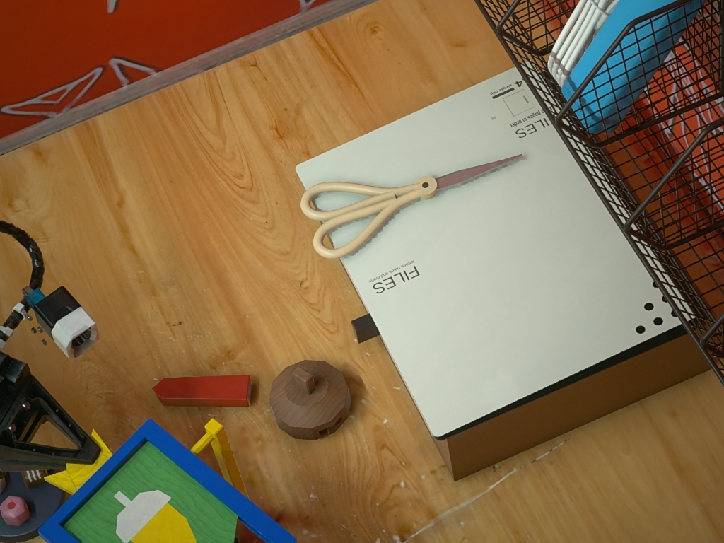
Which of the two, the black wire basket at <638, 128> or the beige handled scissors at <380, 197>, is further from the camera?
beige handled scissors
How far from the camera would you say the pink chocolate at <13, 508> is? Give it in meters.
1.60
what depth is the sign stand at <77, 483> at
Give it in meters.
1.46
